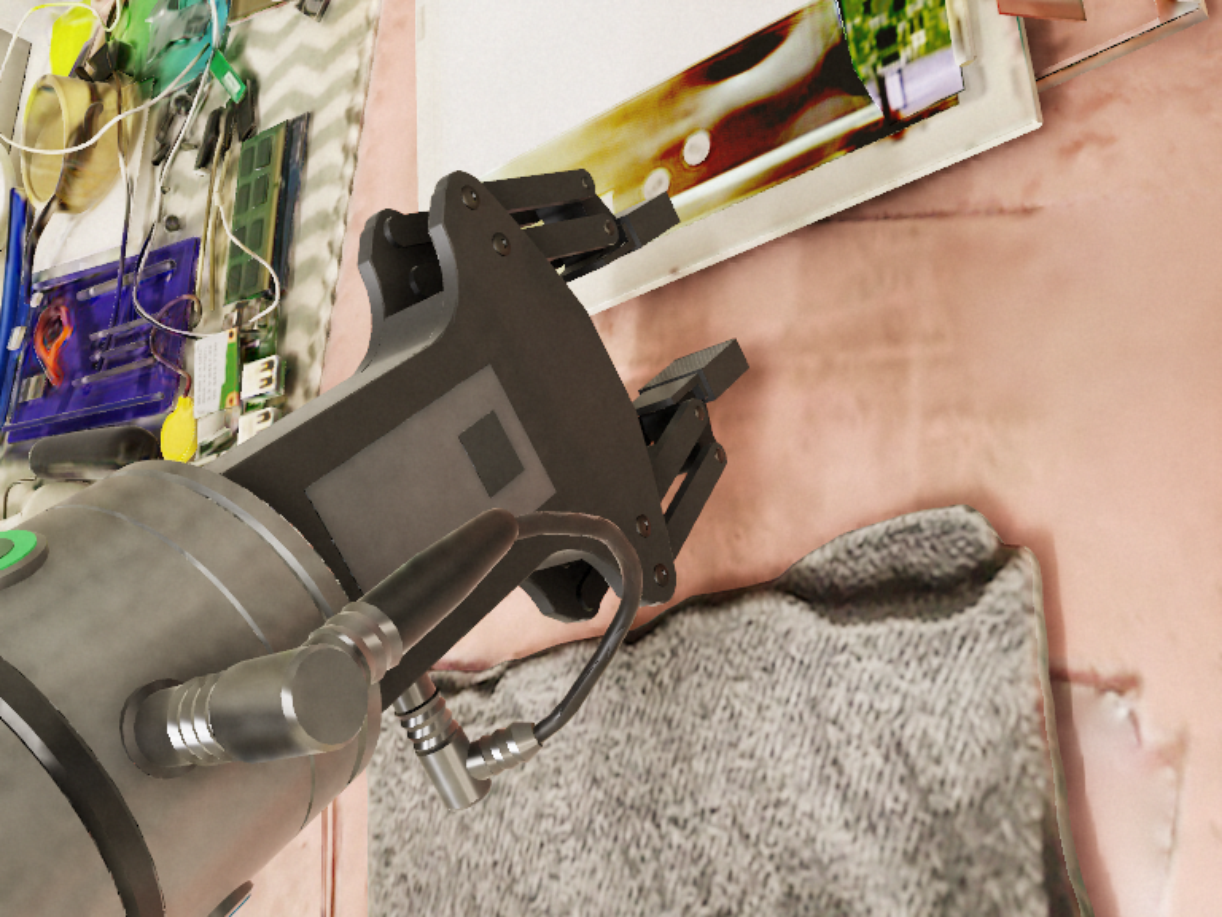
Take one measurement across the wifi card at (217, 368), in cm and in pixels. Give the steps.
Physical size ≈ 2.8 cm
Edges: (217, 334), (217, 412)
Size in pixels = 412 − 334 = 78 px
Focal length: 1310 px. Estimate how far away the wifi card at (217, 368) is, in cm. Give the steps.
Depth = focal length × physical size / size in pixels = 1310 × 2.8 / 78 = 47.0 cm
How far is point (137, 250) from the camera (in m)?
0.541
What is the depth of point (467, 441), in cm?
22.0
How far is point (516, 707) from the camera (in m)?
0.341
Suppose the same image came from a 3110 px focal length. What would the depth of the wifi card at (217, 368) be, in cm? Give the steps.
Depth = focal length × physical size / size in pixels = 3110 × 2.8 / 78 = 111.6 cm
